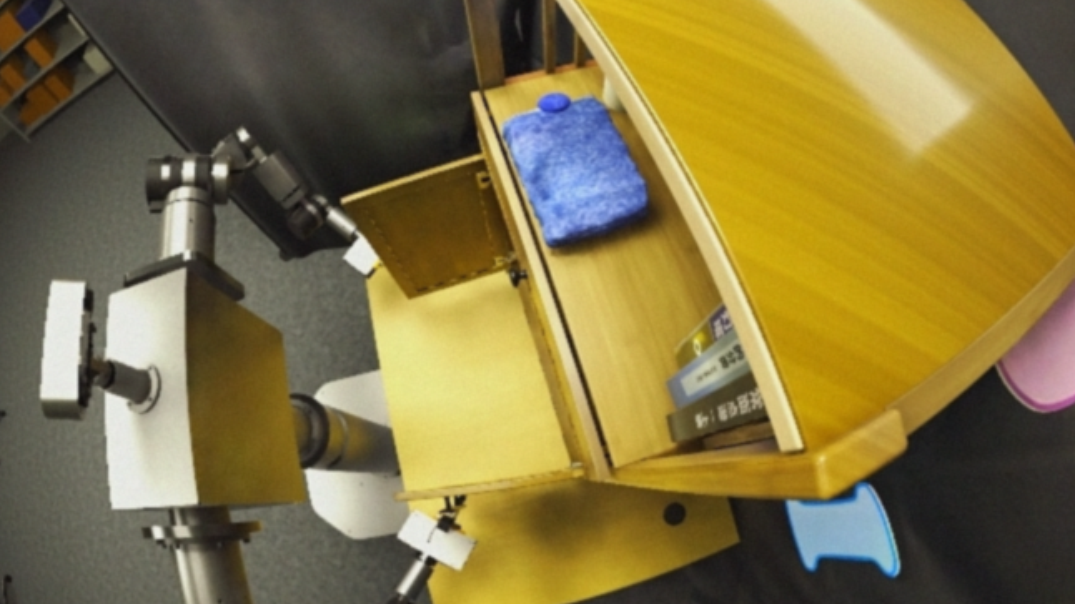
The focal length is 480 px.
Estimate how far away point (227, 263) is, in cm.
236.5
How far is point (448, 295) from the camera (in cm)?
134.5
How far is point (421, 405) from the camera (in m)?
1.215
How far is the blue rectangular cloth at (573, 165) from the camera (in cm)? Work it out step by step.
Actual size ≈ 13.5 cm
Edge pixels: (523, 186), (625, 144)
Size in pixels = √((625 - 523)² + (186 - 144)²) = 110 px
Depth = focal length × actual size / size in pixels = 480 × 13.5 / 110 = 58.9 cm
